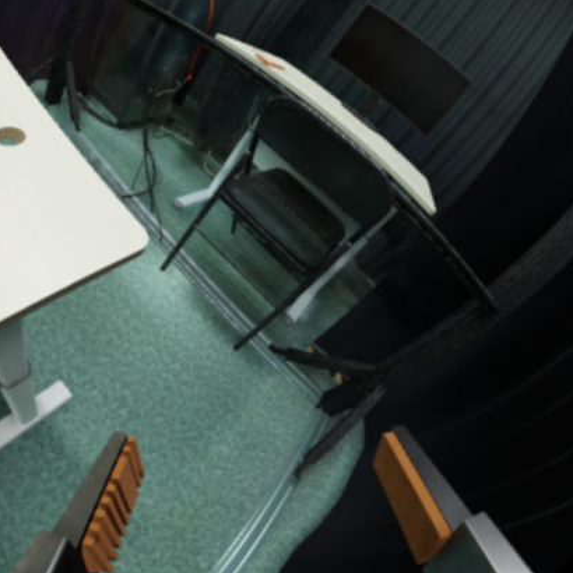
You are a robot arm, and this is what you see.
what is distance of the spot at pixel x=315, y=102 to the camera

Around 30.7 in

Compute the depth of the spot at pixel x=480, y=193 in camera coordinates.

Around 34.7 in

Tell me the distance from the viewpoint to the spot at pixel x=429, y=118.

Around 41.0 in

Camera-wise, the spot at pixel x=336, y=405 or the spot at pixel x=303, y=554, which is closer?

The spot at pixel x=303, y=554

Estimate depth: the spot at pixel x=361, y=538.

Around 28.2 in

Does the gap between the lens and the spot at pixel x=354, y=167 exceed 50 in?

Nope

